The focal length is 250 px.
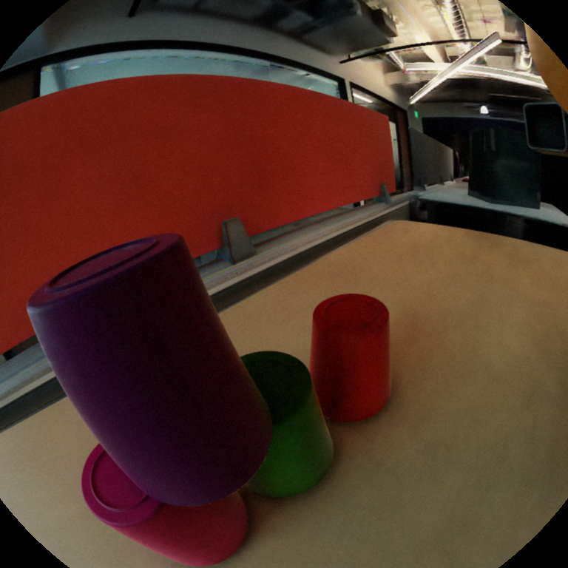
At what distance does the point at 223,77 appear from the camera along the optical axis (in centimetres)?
30.9

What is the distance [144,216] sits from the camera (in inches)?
11.71

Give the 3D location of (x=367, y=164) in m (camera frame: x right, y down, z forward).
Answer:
(0.257, -0.370, 0.668)

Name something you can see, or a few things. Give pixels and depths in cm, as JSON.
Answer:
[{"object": "purple plastic cup", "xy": [141, 359], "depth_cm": 4.6}, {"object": "red plastic cup", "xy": [362, 350], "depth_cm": 14.7}]

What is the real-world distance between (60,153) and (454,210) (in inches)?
59.22

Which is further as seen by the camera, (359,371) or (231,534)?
(359,371)

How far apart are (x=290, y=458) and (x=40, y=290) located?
0.13 m

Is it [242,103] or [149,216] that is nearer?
[149,216]

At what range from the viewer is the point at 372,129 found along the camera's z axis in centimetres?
65.8

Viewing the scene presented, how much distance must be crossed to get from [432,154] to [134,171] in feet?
5.50

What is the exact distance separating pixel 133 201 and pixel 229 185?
0.16 m

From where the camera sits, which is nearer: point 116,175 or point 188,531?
point 188,531

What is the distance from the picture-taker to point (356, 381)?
15.5 centimetres

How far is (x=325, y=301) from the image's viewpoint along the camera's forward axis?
0.18 meters

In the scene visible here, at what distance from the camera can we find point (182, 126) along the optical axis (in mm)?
296

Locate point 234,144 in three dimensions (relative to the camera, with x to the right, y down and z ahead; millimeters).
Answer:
(-85, -237, 365)

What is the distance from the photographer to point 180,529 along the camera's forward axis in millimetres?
61

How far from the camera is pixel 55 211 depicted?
20.5 cm
